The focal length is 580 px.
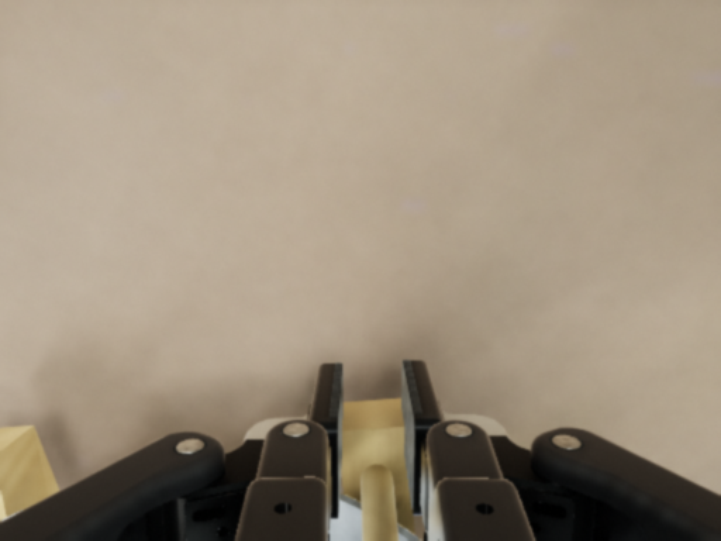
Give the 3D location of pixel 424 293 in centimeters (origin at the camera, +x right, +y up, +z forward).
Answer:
(1.8, -0.7, 16.8)

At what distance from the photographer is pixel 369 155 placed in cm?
15.0

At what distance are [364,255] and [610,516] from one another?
8.7 cm

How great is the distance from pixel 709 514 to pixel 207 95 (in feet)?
0.429

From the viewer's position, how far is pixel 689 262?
16.6cm

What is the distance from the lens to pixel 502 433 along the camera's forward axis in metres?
0.119

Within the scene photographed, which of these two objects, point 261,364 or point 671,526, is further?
point 261,364

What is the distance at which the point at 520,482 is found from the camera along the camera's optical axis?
102 millimetres

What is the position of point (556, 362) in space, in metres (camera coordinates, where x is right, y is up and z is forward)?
(0.061, -0.029, 0.180)

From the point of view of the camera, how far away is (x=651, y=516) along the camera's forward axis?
0.285 feet

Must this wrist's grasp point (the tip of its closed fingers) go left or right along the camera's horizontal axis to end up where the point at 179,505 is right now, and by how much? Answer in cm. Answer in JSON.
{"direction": "left", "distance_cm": 3.4}

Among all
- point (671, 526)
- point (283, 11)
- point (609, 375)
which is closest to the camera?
point (671, 526)

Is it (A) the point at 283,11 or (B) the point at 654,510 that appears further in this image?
(A) the point at 283,11

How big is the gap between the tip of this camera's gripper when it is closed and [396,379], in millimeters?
27

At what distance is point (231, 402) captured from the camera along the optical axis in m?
0.184

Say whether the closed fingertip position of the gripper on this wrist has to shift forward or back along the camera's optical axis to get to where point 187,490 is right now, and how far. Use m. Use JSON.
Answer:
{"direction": "back", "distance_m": 0.058}

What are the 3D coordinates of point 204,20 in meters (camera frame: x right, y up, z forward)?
(-0.036, 0.058, 0.135)

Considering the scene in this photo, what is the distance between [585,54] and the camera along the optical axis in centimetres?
14.0

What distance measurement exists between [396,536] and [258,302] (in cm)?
7.3

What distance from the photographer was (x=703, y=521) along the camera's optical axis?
8.2 cm

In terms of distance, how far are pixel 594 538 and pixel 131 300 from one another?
130 mm

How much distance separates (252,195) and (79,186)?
4.5 cm

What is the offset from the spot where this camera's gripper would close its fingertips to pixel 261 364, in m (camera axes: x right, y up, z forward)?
(-0.033, 0.006, 0.022)

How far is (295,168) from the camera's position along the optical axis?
5.95 inches

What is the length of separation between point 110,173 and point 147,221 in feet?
0.050

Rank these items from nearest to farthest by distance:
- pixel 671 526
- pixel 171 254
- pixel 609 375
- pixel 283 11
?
1. pixel 671 526
2. pixel 283 11
3. pixel 171 254
4. pixel 609 375
